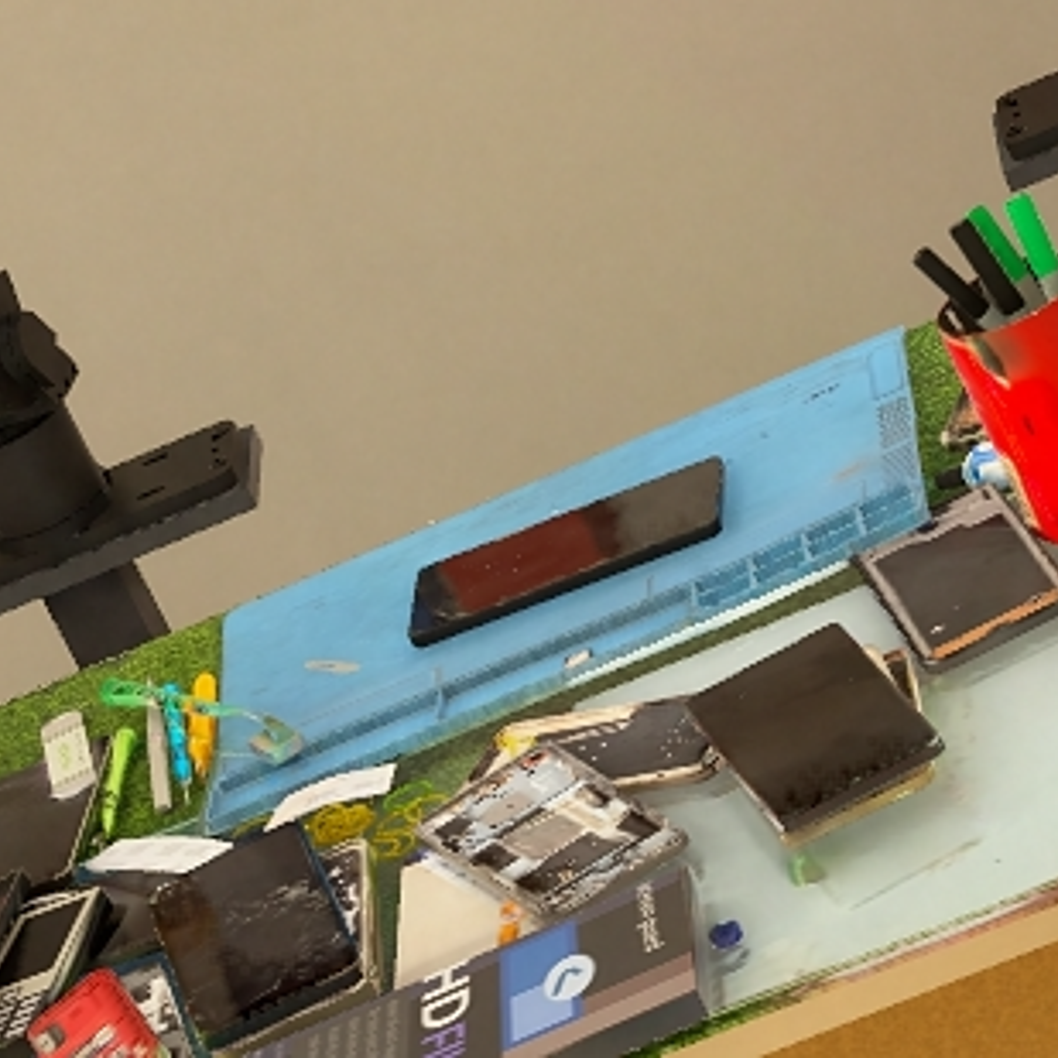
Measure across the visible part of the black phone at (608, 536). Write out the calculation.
Real size ~ 16.1 cm
Opposite edges: (411, 612), (725, 492)
Size in the image = sqrt((725 - 411)**2 + (612 - 492)**2) = 336 px
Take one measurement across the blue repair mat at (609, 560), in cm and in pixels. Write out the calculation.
Real size ~ 36.0 cm
Opposite edges: (215, 728), (916, 430)
Size in the image = sqrt((916 - 215)**2 + (728 - 430)**2) = 762 px
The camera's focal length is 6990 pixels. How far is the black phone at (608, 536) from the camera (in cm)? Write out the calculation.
Depth = focal length * real size / size in the image = 6990 * 16.1 / 336 = 334.9 cm
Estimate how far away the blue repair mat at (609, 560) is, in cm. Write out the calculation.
Depth = focal length * real size / size in the image = 6990 * 36.0 / 762 = 330.2 cm
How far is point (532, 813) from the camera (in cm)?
303.3
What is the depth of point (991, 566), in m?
3.062
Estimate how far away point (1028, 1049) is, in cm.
285.1
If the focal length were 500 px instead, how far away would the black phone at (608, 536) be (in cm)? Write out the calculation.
Depth = focal length * real size / size in the image = 500 * 16.1 / 336 = 24.0 cm
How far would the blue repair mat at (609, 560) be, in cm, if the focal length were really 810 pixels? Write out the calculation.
Depth = focal length * real size / size in the image = 810 * 36.0 / 762 = 38.3 cm
